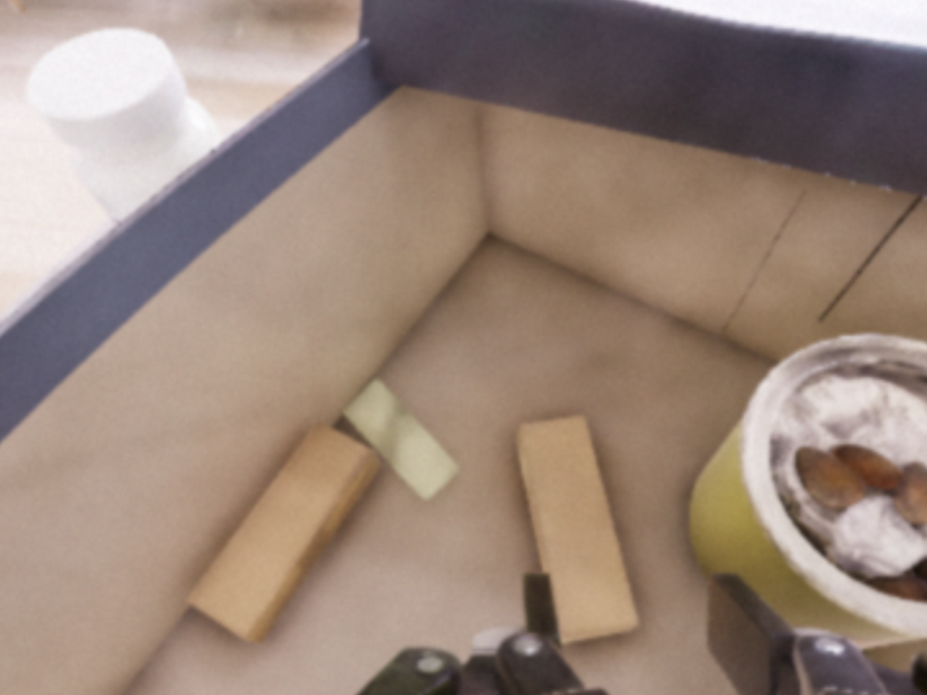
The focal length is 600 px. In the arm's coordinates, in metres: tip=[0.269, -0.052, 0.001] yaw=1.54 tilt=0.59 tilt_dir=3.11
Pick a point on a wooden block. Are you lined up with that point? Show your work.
Wooden block: at (316, 512)
Spot straight below the gripper: (606, 622)
Error right in the picture ~ -0.098 m
Error up in the picture ~ 0.036 m
Picture right, in the arm's axes = (cos(yaw), sin(yaw)) = (cos(1.54), sin(1.54)) = (0.031, 1.000)
Picture up, in the arm's axes = (-sin(yaw), cos(yaw)) = (-1.000, 0.031)
Move = error right * picture right + error up * picture up = -0.098 * (0.031, 1.000) + 0.036 * (-1.000, 0.031) = (-0.039, -0.097) m
Target = tip + move = (0.269, -0.052) + (-0.039, -0.097) = (0.230, -0.149) m
Distance to move = sqrt((-0.039)**2 + (-0.097)**2) = 0.105 m
Lined up (within 0.02 m)? 0.105 >= 0.02, so no
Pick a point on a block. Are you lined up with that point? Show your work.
Block: at (561, 499)
Spot straight below the gripper: (606, 622)
Error right in the picture ~ -0.012 m
Error up in the picture ~ 0.041 m
Picture right, in the arm's axes = (cos(yaw), sin(yaw)) = (cos(1.54), sin(1.54)) = (0.031, 1.000)
Picture up, in the arm's axes = (-sin(yaw), cos(yaw)) = (-1.000, 0.031)
Move = error right * picture right + error up * picture up = -0.012 * (0.031, 1.000) + 0.041 * (-1.000, 0.031) = (-0.041, -0.011) m
Target = tip + move = (0.269, -0.052) + (-0.041, -0.011) = (0.228, -0.063) m
Distance to move = sqrt((-0.041)**2 + (-0.011)**2) = 0.042 m
Lined up (within 0.02 m)? 0.042 >= 0.02, so no
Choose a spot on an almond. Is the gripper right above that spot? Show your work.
Almond: at (827, 479)
Spot straight below the gripper: (606, 622)
Error right in the picture ~ 0.059 m
Error up in the picture ~ 0.034 m
Picture right, in the arm's axes = (cos(yaw), sin(yaw)) = (cos(1.54), sin(1.54)) = (0.031, 1.000)
Picture up, in the arm's axes = (-sin(yaw), cos(yaw)) = (-1.000, 0.031)
Move = error right * picture right + error up * picture up = 0.059 * (0.031, 1.000) + 0.034 * (-1.000, 0.031) = (-0.032, 0.060) m
Target = tip + move = (0.269, -0.052) + (-0.032, 0.060) = (0.237, 0.008) m
Distance to move = sqrt((-0.032)**2 + 0.060**2) = 0.068 m
Lined up (within 0.02 m)? 0.068 >= 0.02, so no
